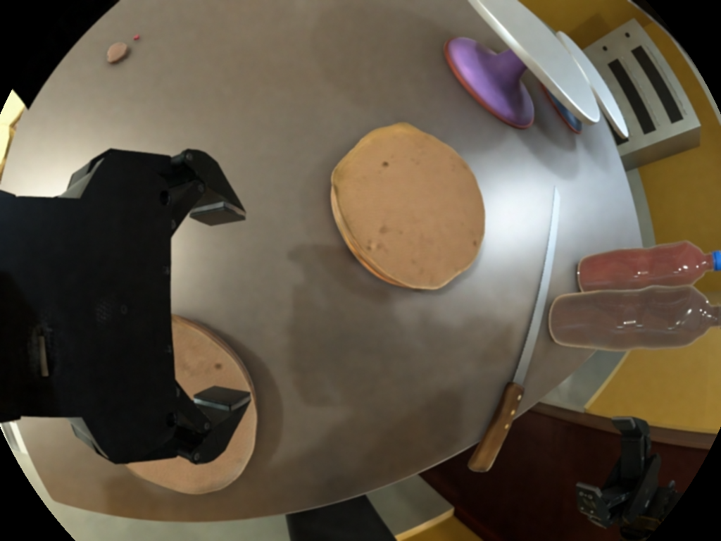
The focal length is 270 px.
Measured in 3D, the distance from the brown syrup bottle seen at (605,318) to pixel (512,359) is 13.5 centimeters.
Measured in 3D, the distance from the white purple turntable seen at (536,42) to the bread knife seen at (507,398) is 47.8 centimeters.
Measured in 3D, the distance from pixel (174,38) to pixel (428,95) is 34.8 centimeters.
Measured in 3D, the distance from pixel (222,139) to pixel (389,77) is 21.9 centimeters.
Measured in 3D, the distance from pixel (160,203) to pixel (70,345) is 5.1 centimeters.
Of pixel (428,95) and the brown syrup bottle seen at (605,318), the more distant from the viewpoint is pixel (428,95).
The distance from the camera to the white purple turntable seen at (536,42) is 22.1 centimeters.
